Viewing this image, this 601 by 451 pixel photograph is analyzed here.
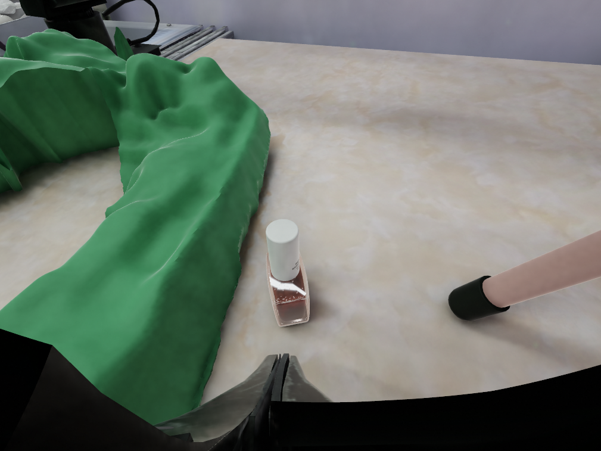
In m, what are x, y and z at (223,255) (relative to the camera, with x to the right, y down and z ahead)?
(-0.047, 0.018, 0.176)

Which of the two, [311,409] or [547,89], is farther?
[547,89]

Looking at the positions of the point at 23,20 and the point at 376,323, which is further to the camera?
the point at 23,20

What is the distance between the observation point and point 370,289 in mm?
184

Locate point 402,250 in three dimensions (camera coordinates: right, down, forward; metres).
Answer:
(0.072, 0.018, 0.204)

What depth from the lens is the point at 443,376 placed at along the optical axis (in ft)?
0.490

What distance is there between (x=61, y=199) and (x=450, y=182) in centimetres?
34.0

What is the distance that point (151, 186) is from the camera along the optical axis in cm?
18.7

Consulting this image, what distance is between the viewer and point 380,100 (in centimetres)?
36.4

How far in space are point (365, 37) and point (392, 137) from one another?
36.6 cm

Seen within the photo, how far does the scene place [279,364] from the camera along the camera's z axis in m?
0.094

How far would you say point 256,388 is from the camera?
0.067m

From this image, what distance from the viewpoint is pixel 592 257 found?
0.350 ft

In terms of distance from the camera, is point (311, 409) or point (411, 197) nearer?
point (311, 409)

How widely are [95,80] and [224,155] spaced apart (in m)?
0.127

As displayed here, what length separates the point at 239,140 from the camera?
232 mm

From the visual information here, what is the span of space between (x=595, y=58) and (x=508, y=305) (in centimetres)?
59.5
